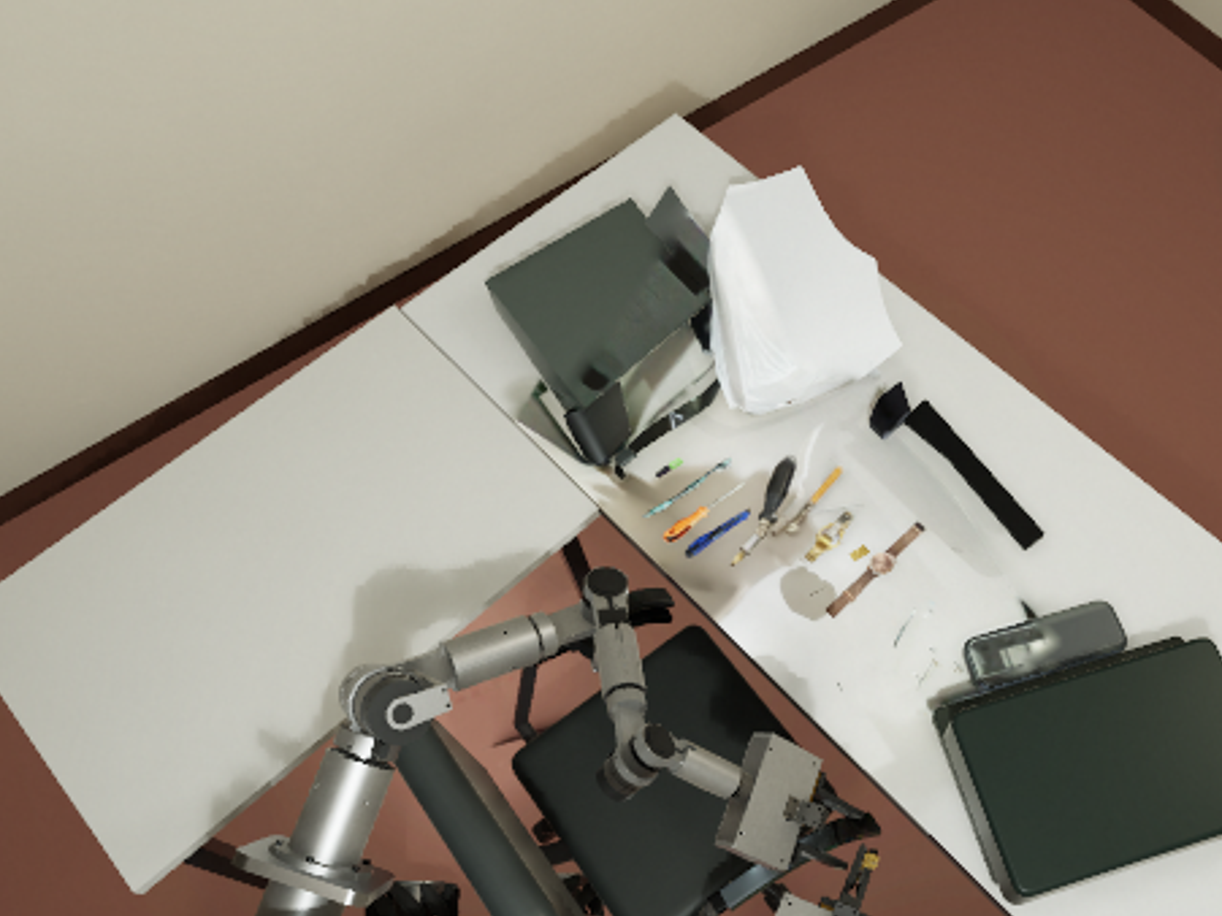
(1) What's the actual width of the white plastic bag?
Solution: Approximately 31 cm.
